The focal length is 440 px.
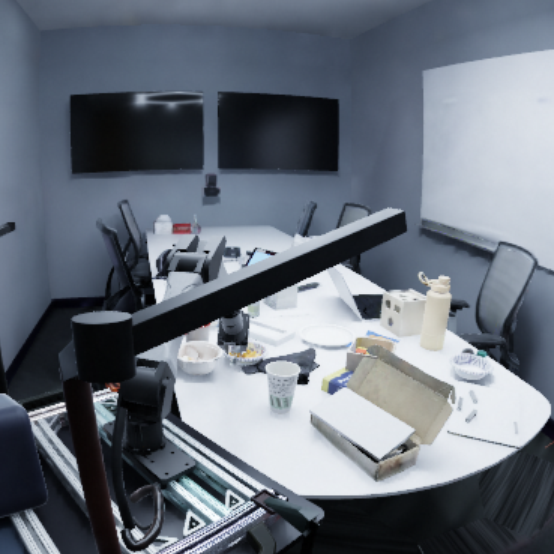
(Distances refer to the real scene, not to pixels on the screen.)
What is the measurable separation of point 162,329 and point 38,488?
1.486 ft

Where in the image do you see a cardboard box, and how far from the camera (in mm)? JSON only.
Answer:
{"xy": [386, 379], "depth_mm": 1061}

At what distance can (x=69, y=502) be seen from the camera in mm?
588

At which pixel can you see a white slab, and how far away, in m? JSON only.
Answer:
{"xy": [343, 418], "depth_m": 0.975}

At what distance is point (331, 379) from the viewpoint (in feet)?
3.96

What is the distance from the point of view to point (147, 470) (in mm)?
634

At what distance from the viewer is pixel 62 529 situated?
0.53 metres

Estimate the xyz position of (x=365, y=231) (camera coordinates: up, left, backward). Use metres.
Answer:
(0.036, -0.073, -0.356)

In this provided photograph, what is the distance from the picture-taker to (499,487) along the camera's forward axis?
181.3 cm

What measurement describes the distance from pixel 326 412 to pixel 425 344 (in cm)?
67.2

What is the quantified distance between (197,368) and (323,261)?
992mm

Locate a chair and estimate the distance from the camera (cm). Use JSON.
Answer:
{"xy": [499, 305], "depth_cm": 224.2}

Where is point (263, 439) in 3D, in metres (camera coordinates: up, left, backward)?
(-0.377, 0.024, -0.984)

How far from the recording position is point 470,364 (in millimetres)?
1383

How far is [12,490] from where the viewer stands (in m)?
0.49

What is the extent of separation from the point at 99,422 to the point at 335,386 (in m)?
0.65

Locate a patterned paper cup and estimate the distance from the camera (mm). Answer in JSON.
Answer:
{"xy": [278, 371], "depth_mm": 1139}

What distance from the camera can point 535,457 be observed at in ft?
6.61
